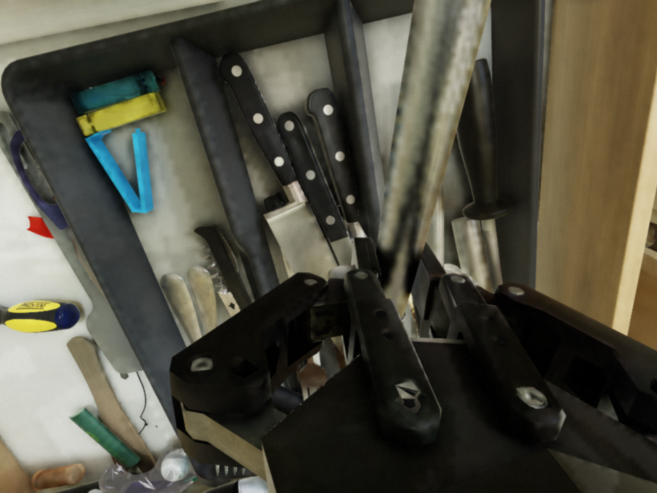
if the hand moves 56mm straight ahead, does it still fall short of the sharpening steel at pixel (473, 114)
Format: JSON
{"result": true}

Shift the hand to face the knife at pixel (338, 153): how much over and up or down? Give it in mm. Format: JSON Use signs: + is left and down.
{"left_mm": 23, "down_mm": -34}

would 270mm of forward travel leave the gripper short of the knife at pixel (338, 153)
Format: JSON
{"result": false}

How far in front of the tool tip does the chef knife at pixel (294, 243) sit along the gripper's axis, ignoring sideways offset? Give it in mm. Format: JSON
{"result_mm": 110}

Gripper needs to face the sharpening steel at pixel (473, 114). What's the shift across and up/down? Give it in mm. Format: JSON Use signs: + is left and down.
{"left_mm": -70, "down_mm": -61}

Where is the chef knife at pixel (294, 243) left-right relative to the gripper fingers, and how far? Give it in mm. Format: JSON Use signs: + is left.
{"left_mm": 58}

